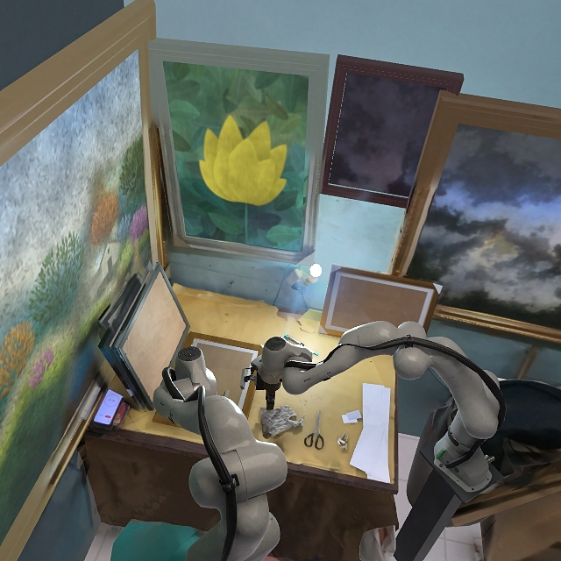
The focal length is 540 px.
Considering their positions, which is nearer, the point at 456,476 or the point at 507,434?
the point at 456,476

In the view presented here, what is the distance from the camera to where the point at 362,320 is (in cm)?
239.9

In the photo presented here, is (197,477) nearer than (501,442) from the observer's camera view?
Yes

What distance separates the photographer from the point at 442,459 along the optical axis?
2008 mm

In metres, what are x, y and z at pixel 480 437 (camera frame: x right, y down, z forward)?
(0.652, 0.512, 1.756)

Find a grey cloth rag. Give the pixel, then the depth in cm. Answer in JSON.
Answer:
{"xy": [276, 423], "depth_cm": 207.4}

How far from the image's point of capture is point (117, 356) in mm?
1856

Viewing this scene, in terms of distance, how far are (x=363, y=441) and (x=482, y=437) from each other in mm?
464

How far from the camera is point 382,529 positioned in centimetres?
206.3

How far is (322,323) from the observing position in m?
2.433

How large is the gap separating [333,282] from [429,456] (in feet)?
2.587

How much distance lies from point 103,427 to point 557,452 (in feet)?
6.020

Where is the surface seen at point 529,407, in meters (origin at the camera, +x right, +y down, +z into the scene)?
(1.037, 0.527, 2.243)

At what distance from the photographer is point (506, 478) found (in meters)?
2.357

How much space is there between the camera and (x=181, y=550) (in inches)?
93.16

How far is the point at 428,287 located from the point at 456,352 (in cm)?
62.3

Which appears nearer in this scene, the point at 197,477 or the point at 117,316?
the point at 197,477

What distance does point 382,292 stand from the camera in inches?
91.09

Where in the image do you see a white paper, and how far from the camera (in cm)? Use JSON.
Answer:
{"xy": [371, 393], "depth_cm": 223.1}
